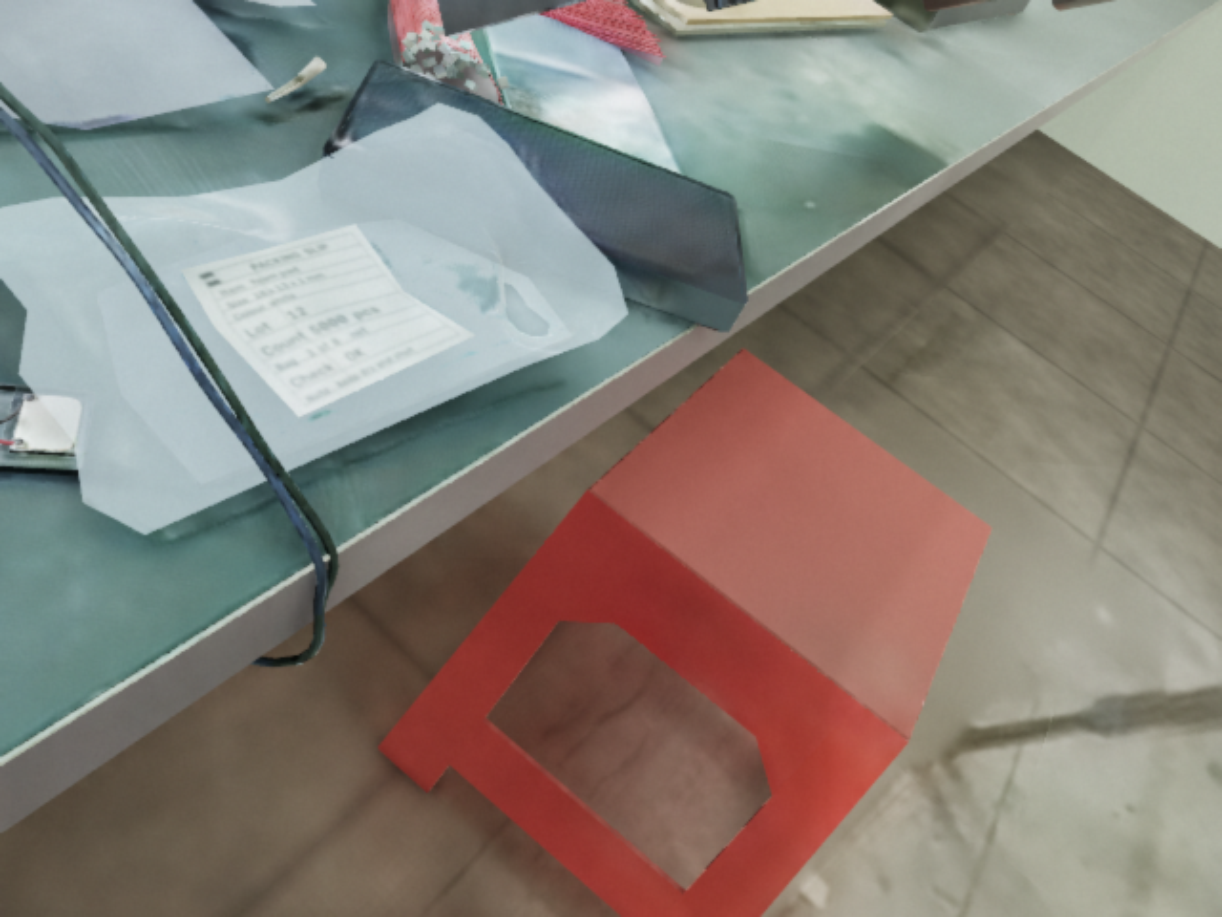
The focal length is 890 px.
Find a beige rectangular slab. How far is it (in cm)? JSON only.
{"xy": [724, 29], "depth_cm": 58.1}
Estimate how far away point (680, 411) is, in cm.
79.1
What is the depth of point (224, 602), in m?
0.195
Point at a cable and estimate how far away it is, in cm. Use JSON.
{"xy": [275, 467], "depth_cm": 20.3}
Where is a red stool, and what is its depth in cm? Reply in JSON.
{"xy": [774, 610], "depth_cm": 67.1}
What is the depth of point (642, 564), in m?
0.688
